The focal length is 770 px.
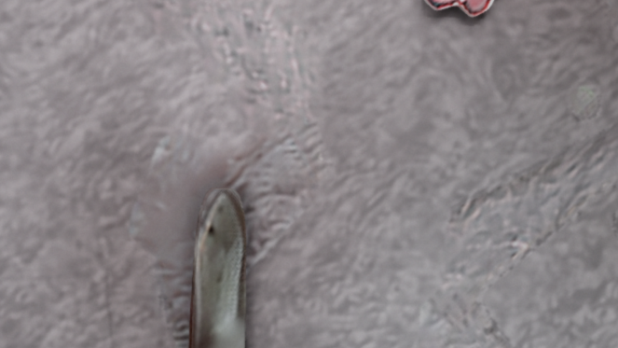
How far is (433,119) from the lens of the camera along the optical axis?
10.7 cm

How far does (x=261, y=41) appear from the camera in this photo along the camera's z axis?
0.345 feet

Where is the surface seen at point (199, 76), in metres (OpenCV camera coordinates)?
(-0.015, -0.013, 0.105)

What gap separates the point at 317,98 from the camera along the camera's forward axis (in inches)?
4.18

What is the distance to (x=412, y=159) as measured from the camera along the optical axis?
0.353ft

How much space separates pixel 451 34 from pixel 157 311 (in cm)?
5.6

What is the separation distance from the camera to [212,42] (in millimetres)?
105

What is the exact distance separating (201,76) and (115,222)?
2.3cm

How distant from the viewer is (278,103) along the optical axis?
0.106 metres

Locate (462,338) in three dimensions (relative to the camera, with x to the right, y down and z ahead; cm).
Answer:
(2.2, 2.3, 11.0)

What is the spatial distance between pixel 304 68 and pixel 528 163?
0.112 ft

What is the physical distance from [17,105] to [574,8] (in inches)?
3.06

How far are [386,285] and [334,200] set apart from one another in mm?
14

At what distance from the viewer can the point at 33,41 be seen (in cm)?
10.4

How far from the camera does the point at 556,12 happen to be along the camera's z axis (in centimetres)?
10.7

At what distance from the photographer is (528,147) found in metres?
0.108

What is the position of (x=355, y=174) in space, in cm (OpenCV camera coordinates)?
(0.6, 0.0, 10.7)
